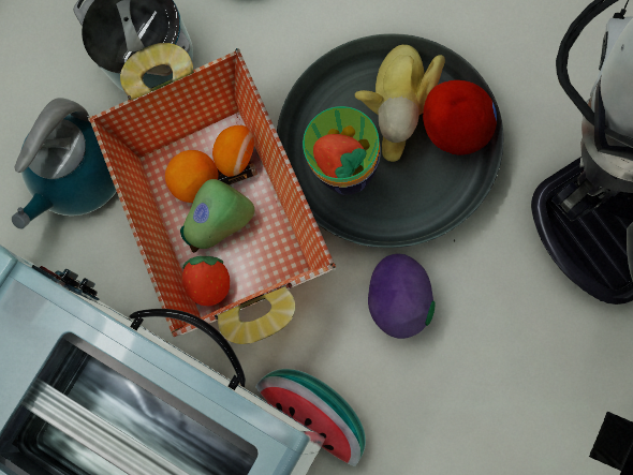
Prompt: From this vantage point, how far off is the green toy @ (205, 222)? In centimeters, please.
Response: 95.3

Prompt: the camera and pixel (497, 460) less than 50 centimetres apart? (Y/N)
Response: N

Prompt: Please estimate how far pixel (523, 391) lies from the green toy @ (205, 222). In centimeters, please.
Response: 38.2

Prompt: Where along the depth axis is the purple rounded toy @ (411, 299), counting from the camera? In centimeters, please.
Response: 91.1

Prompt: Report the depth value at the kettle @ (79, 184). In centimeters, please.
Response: 97.6

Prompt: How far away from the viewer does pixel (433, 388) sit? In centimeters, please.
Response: 95.1

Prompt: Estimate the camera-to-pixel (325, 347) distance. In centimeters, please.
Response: 97.1

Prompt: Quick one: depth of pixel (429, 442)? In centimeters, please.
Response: 94.0

